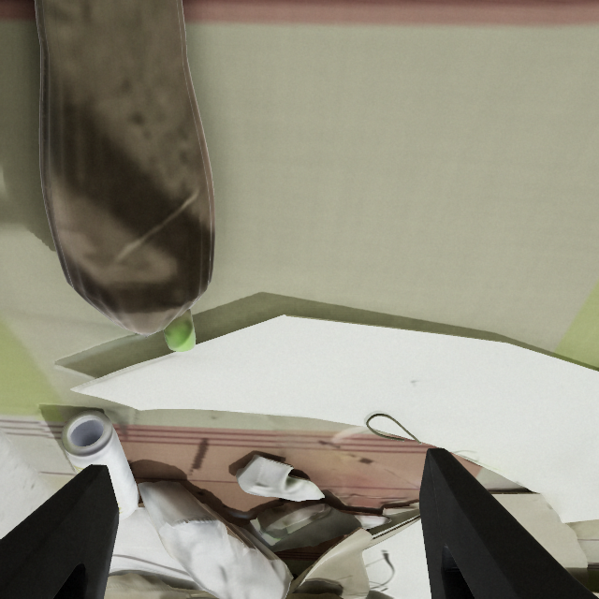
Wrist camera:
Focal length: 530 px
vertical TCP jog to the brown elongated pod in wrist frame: up by 0.06 metres
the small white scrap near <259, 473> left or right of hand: left
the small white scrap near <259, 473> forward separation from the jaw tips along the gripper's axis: 0.09 metres
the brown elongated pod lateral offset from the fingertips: left by 0.02 metres
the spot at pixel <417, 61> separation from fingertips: 0.08 metres
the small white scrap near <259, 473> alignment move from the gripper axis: left by 0.01 metres / down by 0.10 metres
